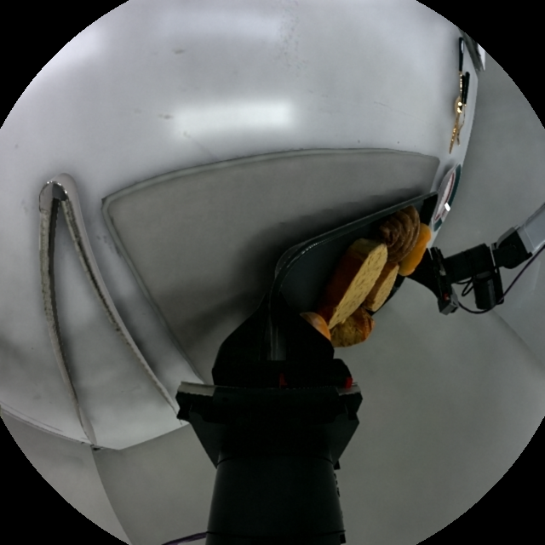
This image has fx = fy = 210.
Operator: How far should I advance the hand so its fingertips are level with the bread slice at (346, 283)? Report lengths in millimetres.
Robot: 34 millimeters
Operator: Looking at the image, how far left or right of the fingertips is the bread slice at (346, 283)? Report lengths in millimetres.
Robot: right: 69 millimeters
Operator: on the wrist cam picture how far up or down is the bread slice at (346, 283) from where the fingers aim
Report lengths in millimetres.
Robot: up: 11 millimeters
